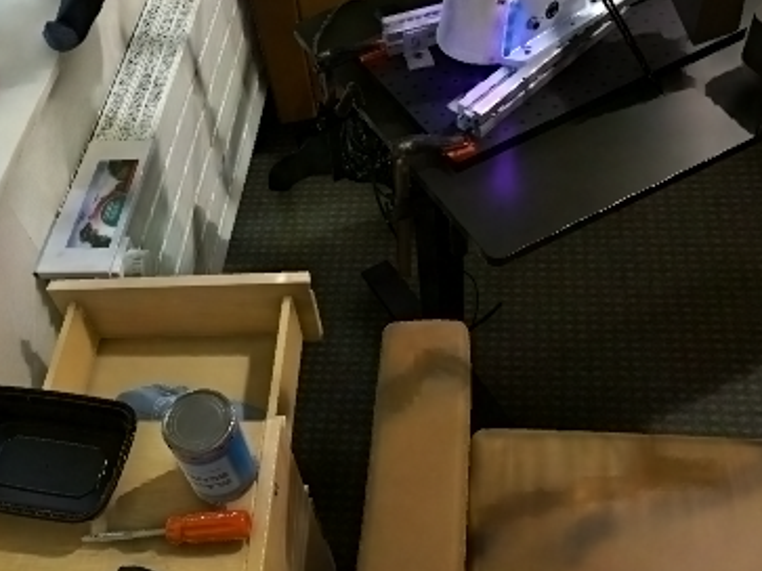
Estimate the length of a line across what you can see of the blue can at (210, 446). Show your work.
Actual size ≈ 7.2 cm
Endpoints: (178, 462), (243, 430)
Size in pixels = √((243 - 178)² + (462 - 430)²) = 72 px
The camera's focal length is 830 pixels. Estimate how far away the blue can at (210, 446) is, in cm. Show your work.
Distance = focal length · actual size / size in pixels = 830 · 7.2 / 72 = 83.0 cm
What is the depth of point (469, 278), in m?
1.934
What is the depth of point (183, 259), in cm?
160.3
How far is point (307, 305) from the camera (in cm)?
117.1
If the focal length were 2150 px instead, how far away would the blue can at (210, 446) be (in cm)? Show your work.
Distance = focal length · actual size / size in pixels = 2150 · 7.2 / 72 = 215.0 cm
